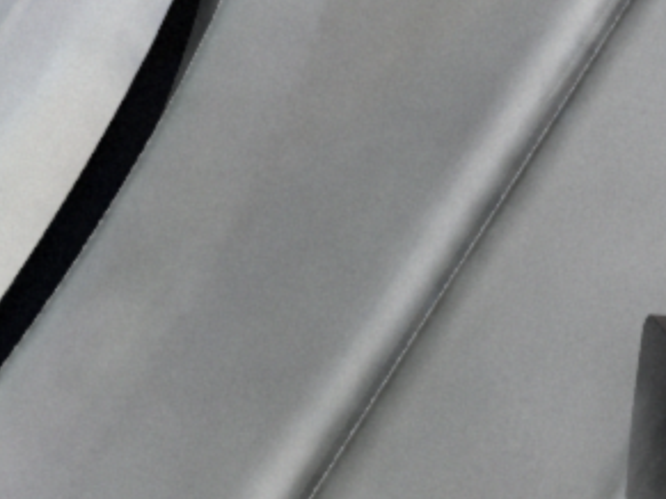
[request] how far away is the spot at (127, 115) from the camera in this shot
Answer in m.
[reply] 0.279
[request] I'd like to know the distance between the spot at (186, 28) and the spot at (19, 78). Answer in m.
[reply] 0.077
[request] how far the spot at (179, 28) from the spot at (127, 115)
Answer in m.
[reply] 0.027
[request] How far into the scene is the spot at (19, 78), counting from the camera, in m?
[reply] 0.220
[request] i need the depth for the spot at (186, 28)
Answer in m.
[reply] 0.291
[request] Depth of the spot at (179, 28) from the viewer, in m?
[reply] 0.291
